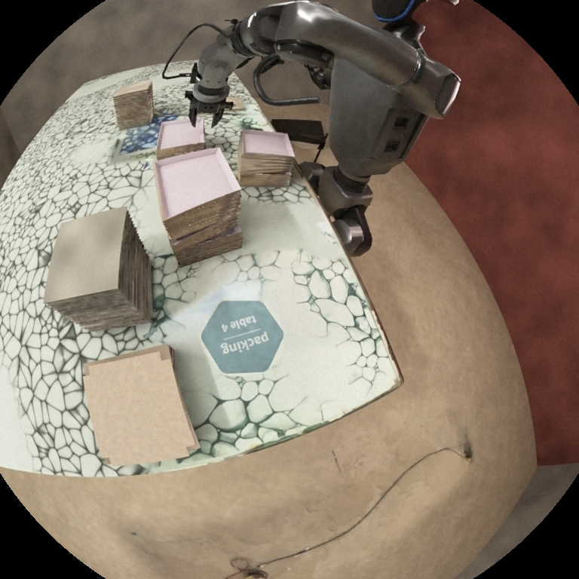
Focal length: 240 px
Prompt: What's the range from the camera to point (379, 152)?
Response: 36.4 cm

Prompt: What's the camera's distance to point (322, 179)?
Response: 56.7 cm

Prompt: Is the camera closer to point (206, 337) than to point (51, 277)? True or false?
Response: false

